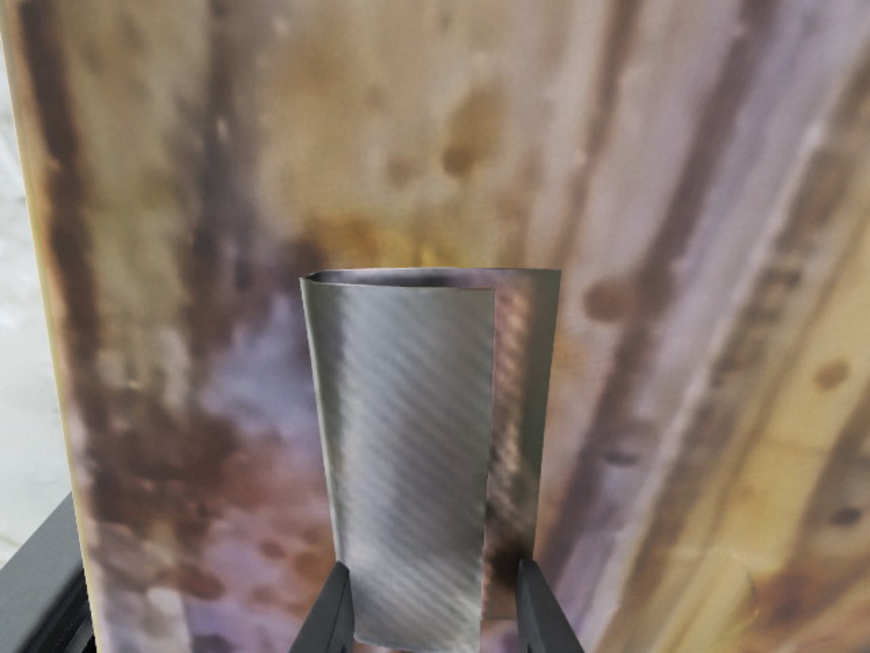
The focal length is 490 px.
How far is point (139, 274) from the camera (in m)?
0.142
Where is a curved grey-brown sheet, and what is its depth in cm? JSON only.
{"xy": [473, 427], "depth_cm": 8.5}
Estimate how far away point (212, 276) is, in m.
0.143
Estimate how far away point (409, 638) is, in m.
0.111
